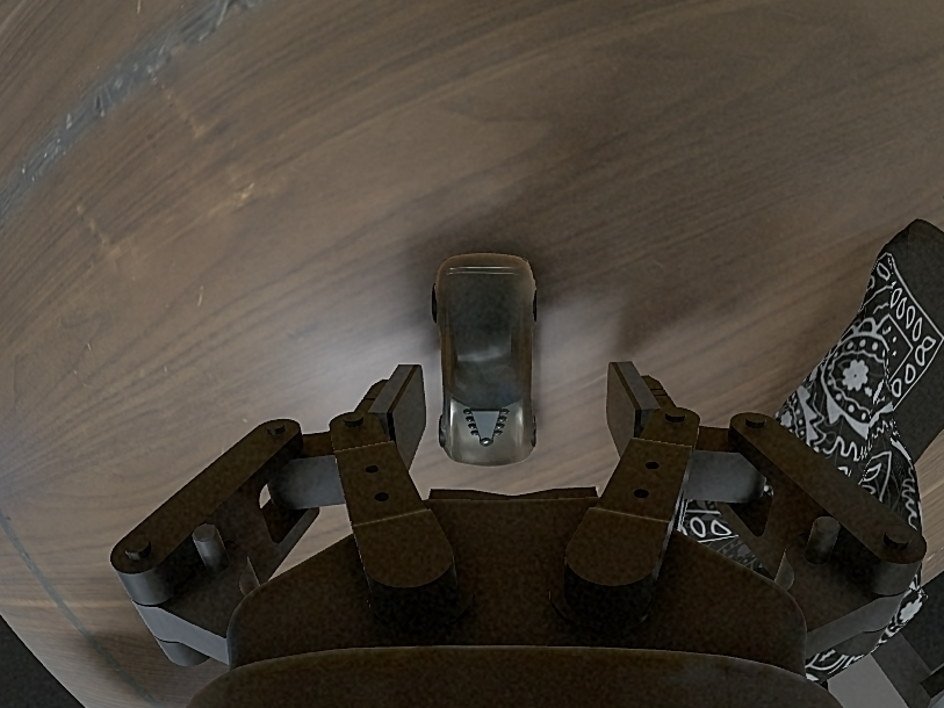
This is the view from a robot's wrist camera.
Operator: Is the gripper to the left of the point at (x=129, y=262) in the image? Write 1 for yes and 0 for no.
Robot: 0
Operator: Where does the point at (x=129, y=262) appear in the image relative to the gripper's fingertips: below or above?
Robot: In the image, the point at (x=129, y=262) is above the gripper's fingertips.
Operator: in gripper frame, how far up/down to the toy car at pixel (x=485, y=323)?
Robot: Go 21 mm up.
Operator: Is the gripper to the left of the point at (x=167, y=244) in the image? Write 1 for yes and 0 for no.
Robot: 0
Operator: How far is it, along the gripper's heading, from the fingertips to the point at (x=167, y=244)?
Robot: 26 mm more.
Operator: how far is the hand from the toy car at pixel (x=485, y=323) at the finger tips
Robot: approx 24 mm
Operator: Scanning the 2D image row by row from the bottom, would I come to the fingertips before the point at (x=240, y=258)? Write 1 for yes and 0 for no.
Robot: 1.
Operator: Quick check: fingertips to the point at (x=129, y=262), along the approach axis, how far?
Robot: I'd say 26 mm.
